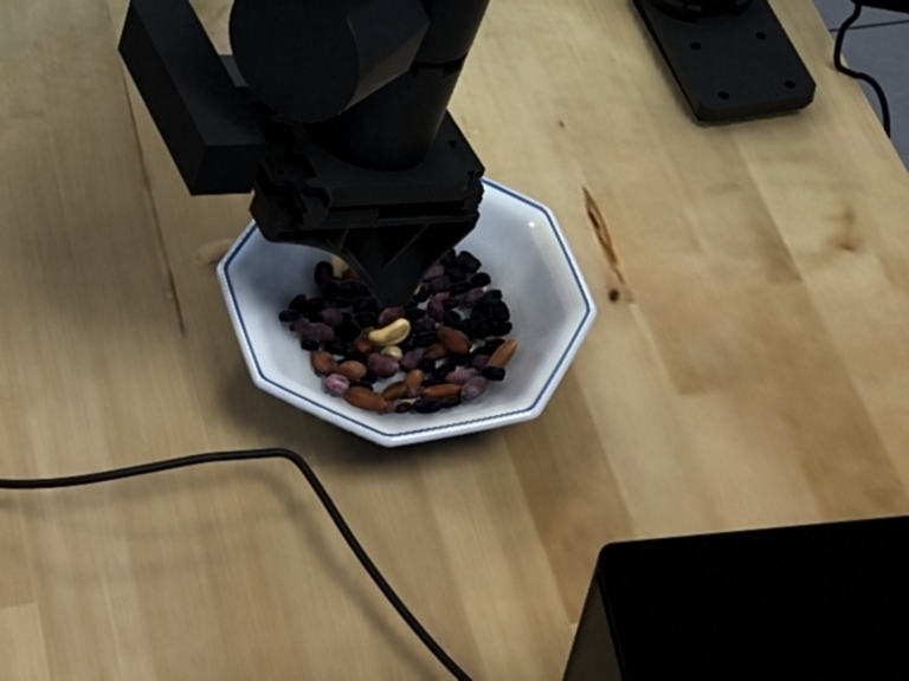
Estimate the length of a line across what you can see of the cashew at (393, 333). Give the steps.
Physical size ≈ 1.9 cm
Opposite edges: (372, 343), (409, 326)
Size in pixels = √((409 - 372)² + (343 - 326)²) = 41 px
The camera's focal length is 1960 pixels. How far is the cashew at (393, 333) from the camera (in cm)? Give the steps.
Distance = focal length × physical size / size in pixels = 1960 × 1.9 / 41 = 90.8 cm
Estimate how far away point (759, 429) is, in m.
0.945
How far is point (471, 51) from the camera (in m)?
1.092
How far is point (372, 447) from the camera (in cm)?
91.6
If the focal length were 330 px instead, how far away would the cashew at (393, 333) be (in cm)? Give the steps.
Distance = focal length × physical size / size in pixels = 330 × 1.9 / 41 = 15.3 cm
